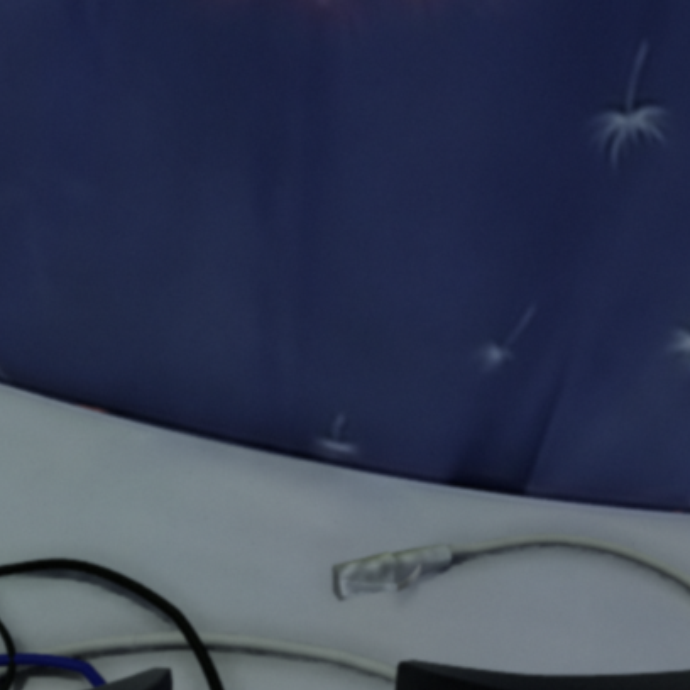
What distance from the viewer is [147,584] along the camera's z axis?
7.80 inches

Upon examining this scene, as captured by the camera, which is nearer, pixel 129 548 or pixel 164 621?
pixel 164 621

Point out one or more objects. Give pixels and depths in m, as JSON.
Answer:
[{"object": "clear cable plug", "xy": [391, 579], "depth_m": 0.206}, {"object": "white network cable", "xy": [655, 564], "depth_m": 0.220}, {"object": "black power cord", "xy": [9, 677], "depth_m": 0.148}]

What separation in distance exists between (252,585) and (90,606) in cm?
5.7

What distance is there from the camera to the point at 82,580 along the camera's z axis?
19.3cm

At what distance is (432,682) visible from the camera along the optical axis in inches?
2.83

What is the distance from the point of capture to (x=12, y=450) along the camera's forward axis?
0.238m

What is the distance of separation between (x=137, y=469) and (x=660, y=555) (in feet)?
0.734

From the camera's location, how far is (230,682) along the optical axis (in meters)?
0.173

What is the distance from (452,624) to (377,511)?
58 millimetres

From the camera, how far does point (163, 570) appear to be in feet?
0.670

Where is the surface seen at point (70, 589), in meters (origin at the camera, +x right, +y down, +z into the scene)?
(-0.092, 0.089, 0.189)

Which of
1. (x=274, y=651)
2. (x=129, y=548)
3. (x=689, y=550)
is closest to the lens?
(x=274, y=651)

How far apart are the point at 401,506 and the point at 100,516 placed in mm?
119

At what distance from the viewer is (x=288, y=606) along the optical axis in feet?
0.657

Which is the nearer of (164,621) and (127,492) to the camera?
(164,621)

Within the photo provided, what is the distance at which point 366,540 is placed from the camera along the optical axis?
22.9 cm

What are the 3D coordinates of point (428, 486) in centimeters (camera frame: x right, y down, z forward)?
(3.6, 6.0, 25.5)
